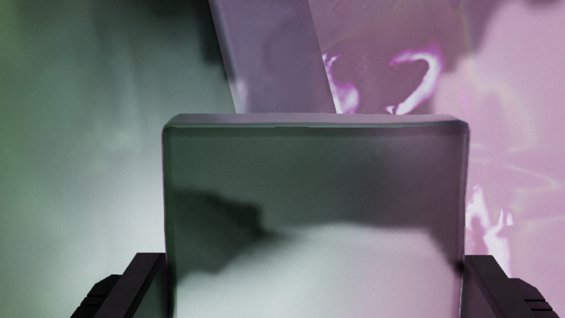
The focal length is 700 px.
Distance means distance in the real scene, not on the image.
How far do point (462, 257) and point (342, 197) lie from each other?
2.7 centimetres

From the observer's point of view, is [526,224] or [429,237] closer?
[429,237]

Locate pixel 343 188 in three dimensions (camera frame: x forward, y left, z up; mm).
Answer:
(136, -12, -6)

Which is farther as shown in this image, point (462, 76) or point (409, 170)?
point (462, 76)

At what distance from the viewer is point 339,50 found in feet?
0.767

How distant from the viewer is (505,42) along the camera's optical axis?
235 mm

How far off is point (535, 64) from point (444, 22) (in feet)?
0.114

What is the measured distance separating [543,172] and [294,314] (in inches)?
5.50

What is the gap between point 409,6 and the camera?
23.1 cm

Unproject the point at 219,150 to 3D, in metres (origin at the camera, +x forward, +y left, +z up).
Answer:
(0.136, 0.012, 0.002)

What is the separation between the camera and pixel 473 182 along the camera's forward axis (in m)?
0.247

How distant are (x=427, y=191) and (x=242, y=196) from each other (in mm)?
36

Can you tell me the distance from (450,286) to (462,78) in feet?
0.374

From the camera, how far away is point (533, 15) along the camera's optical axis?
0.233 meters

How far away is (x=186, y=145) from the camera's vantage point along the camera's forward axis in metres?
0.136

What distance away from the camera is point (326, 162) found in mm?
135

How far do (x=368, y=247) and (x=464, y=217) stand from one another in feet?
0.064

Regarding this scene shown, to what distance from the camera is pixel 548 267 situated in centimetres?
25.6

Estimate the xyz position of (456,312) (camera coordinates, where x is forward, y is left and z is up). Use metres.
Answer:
(0.142, -0.035, -0.031)

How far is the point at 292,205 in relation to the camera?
138mm

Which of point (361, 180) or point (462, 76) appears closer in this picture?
point (361, 180)
